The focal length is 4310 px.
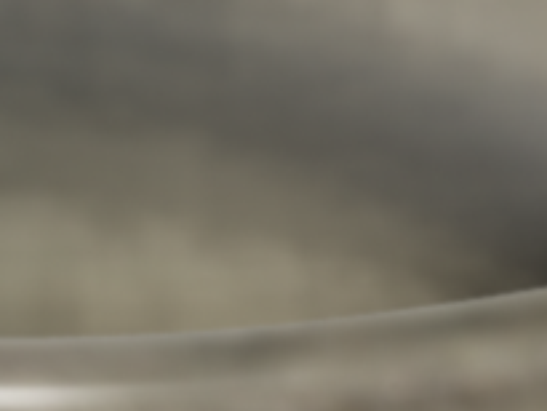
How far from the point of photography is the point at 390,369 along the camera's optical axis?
0.466m

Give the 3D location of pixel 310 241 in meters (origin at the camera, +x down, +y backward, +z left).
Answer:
(0.004, -0.503, -0.004)

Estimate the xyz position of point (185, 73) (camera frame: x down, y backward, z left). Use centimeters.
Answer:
(-1.5, -49.3, 1.0)

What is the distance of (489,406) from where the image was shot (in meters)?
0.468

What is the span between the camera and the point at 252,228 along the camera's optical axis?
1.653ft

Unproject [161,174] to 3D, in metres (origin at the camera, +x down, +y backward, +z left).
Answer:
(-0.004, -0.502, 0.013)

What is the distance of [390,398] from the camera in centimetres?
46.5

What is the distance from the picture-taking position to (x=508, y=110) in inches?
19.25

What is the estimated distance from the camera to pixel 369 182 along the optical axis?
19.58 inches

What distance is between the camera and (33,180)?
505mm

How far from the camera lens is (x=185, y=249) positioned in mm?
507

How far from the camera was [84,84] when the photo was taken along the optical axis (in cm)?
49.7
